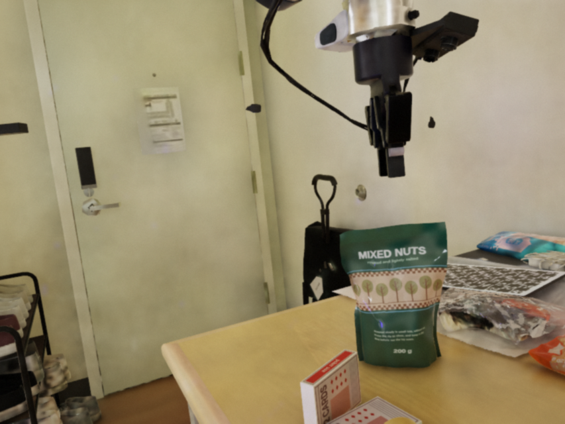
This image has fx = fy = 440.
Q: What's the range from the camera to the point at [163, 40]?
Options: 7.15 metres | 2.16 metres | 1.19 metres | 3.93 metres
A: 2.16 metres
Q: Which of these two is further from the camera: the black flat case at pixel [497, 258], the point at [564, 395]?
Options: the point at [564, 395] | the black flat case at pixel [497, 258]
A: the black flat case at pixel [497, 258]
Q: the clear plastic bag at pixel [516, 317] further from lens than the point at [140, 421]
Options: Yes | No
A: No
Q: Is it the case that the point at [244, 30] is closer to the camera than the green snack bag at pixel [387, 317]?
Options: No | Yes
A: No
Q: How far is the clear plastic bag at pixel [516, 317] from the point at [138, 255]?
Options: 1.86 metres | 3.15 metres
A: 1.86 metres
